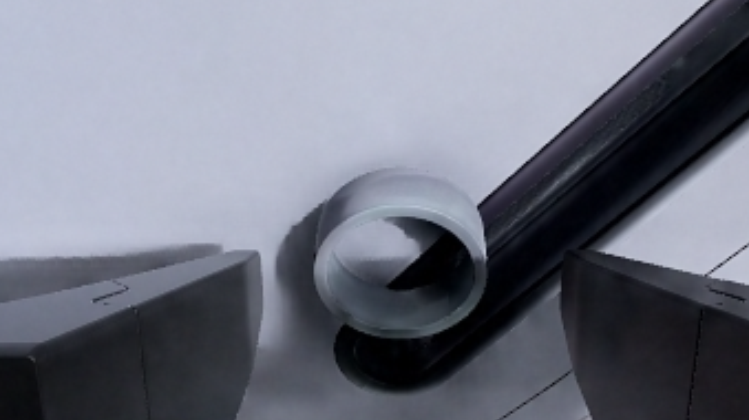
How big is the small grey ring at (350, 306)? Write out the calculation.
Actual size ≈ 2.6 cm
Edges: (313, 253), (485, 253)
Size in pixels = 485 − 313 = 172 px
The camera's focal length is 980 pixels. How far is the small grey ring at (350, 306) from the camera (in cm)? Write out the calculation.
Depth = focal length × actual size ÷ size in pixels = 980 × 2.6 ÷ 172 = 14.8 cm
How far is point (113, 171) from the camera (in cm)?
15.5
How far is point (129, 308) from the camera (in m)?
0.096
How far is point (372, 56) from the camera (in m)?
0.144
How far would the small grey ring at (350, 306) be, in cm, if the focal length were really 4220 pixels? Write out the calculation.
Depth = focal length × actual size ÷ size in pixels = 4220 × 2.6 ÷ 172 = 63.8 cm
